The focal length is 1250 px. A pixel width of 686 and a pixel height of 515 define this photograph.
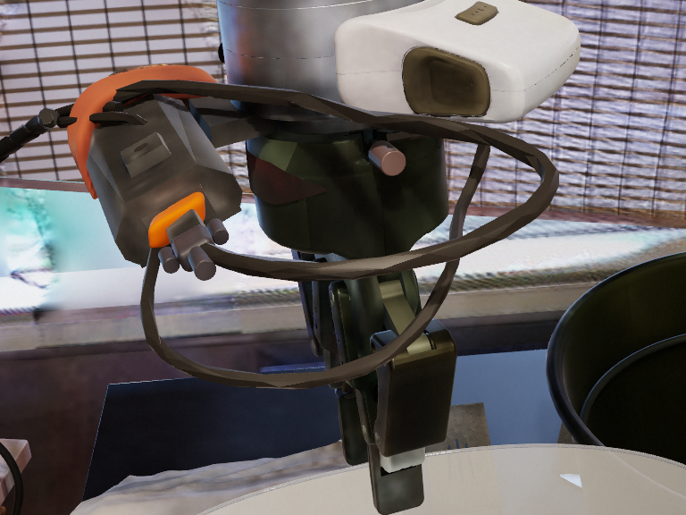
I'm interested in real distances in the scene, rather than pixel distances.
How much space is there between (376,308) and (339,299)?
0.025 m

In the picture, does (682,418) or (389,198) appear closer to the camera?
(389,198)

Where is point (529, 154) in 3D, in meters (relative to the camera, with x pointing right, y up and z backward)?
(0.058, 0.032, -0.387)

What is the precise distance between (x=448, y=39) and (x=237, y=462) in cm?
68.8

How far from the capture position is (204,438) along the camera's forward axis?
111.1cm

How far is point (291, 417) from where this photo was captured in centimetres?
113.0

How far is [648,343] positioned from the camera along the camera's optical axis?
0.791 m

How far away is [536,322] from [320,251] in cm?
140.7

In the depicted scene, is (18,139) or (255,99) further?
(18,139)

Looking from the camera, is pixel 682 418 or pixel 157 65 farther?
pixel 682 418

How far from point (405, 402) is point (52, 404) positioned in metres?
1.494

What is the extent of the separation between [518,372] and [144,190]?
0.810 m

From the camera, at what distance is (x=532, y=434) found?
108.2 cm

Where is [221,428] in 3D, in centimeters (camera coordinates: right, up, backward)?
(-10.9, -15.3, -112.2)

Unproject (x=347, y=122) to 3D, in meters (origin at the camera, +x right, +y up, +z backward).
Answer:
(0.001, 0.049, -0.454)

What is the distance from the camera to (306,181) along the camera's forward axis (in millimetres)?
460

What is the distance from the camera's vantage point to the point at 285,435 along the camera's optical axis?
3.628ft

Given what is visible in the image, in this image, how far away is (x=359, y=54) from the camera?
427mm

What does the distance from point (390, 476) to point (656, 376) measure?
329mm

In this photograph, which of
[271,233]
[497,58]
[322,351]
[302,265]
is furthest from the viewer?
[322,351]

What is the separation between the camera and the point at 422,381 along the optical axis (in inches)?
18.24

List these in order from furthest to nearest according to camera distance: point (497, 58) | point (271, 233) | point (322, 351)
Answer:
point (322, 351), point (271, 233), point (497, 58)

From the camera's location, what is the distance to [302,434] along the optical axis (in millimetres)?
1106
